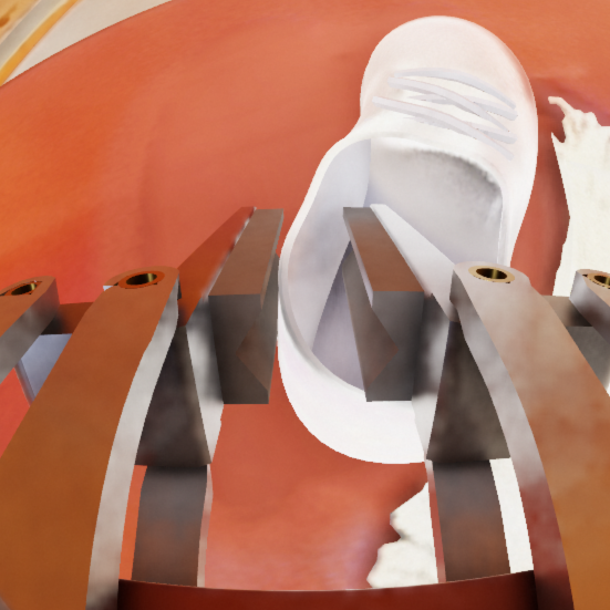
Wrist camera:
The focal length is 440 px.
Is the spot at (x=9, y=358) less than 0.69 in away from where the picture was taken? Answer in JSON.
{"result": false}

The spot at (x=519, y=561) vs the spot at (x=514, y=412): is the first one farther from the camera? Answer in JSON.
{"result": true}

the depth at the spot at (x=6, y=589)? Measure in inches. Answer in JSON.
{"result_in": 0.6}

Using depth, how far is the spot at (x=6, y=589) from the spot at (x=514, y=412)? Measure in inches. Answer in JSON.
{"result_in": 1.3}

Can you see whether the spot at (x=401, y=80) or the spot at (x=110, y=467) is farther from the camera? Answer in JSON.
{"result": "spot at (x=401, y=80)"}

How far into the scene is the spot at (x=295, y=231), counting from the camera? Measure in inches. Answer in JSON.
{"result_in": 3.7}

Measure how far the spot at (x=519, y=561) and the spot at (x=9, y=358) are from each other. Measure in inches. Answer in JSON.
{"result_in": 5.5}

